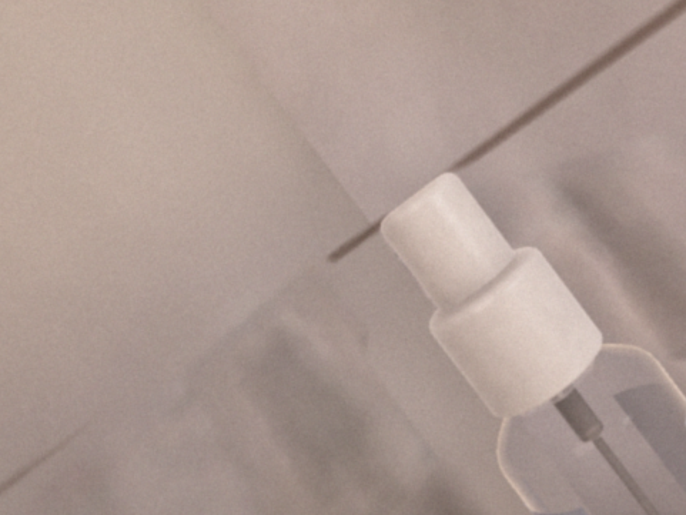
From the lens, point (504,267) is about 11.4 cm away.
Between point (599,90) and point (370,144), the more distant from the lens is point (370,144).
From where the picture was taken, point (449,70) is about 16.8 cm away.
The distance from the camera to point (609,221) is 16.1 cm.
